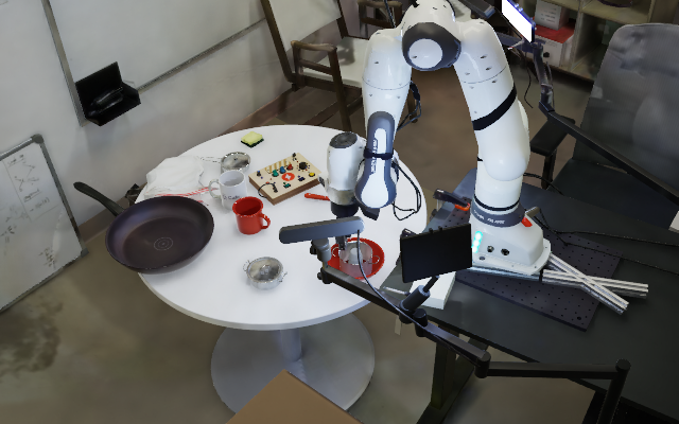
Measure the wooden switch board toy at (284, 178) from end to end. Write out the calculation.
Real span ≈ 20.2 cm
Edges: (257, 191), (313, 165)
Apparent span = √((313 − 257)² + (191 − 165)²) = 62 px
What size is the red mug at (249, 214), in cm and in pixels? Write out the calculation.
Real span ≈ 11.7 cm
Edges: (242, 197), (257, 233)
Apparent span = √((257 − 242)² + (233 − 197)²) = 39 px
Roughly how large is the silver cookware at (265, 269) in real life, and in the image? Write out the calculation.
Real span ≈ 10.3 cm
Edges: (246, 269), (283, 269)
Apparent span = 283 − 246 = 37 px
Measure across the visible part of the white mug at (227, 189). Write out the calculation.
Real span ≈ 11.3 cm
Edges: (218, 199), (243, 173)
Apparent span = √((243 − 218)² + (199 − 173)²) = 36 px
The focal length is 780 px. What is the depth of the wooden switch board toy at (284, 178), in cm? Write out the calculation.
Distance = focal length × real span ÷ apparent span = 780 × 20.2 ÷ 62 = 254.1 cm
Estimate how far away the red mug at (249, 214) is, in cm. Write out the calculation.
Distance = focal length × real span ÷ apparent span = 780 × 11.7 ÷ 39 = 234.0 cm
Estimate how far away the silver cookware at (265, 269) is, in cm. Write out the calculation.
Distance = focal length × real span ÷ apparent span = 780 × 10.3 ÷ 37 = 217.1 cm
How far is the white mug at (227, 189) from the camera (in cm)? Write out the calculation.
Distance = focal length × real span ÷ apparent span = 780 × 11.3 ÷ 36 = 244.8 cm
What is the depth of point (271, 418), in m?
0.82
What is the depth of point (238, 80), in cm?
373.4
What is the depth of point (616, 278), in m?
1.98
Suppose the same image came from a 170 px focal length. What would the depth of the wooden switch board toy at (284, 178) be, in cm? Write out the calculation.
Distance = focal length × real span ÷ apparent span = 170 × 20.2 ÷ 62 = 55.4 cm
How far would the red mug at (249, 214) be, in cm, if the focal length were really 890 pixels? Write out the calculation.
Distance = focal length × real span ÷ apparent span = 890 × 11.7 ÷ 39 = 267.0 cm
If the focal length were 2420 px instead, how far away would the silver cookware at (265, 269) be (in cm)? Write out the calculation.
Distance = focal length × real span ÷ apparent span = 2420 × 10.3 ÷ 37 = 673.7 cm
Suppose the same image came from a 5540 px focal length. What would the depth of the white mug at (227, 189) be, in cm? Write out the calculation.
Distance = focal length × real span ÷ apparent span = 5540 × 11.3 ÷ 36 = 1738.9 cm
